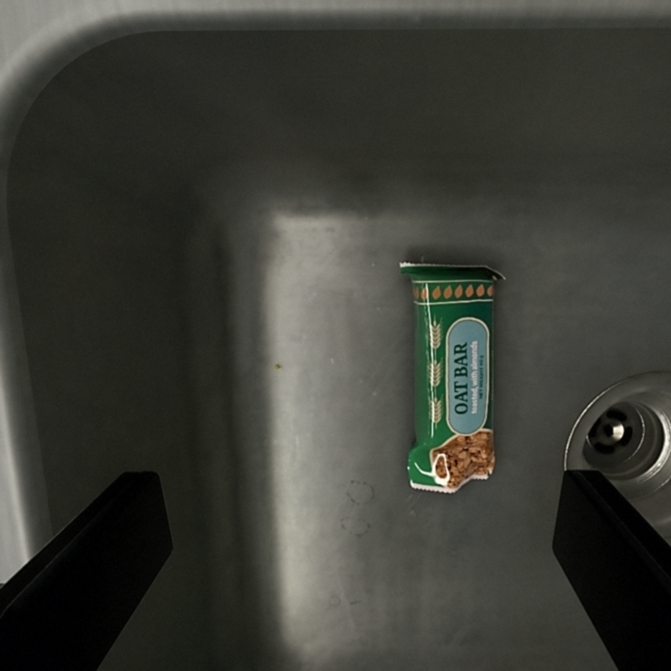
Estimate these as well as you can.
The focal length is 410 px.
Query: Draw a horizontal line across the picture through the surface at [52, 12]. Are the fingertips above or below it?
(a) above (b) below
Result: b
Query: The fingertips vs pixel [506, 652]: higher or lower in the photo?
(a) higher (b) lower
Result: a
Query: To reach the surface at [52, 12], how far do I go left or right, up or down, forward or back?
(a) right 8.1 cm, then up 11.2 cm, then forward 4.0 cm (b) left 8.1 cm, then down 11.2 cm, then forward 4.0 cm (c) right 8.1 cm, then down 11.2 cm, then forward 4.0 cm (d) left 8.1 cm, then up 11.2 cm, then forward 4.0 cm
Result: d
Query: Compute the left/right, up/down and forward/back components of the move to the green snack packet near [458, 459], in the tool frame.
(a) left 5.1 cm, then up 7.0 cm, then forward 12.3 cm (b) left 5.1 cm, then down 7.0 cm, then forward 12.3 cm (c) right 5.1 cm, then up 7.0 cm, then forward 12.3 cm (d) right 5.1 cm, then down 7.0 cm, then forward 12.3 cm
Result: d
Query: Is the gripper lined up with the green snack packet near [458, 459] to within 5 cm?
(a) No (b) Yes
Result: a
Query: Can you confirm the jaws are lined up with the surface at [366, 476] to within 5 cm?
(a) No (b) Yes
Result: a
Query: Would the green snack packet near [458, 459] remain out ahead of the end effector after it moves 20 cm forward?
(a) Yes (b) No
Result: b
